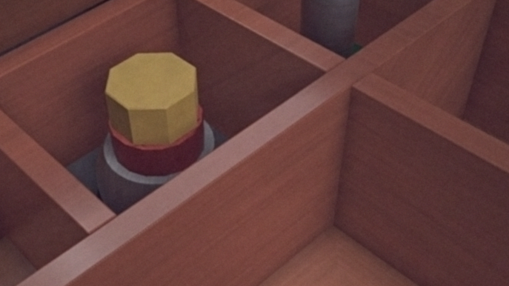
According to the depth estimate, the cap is 151 millimeters from the camera.
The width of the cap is 21 millimeters.
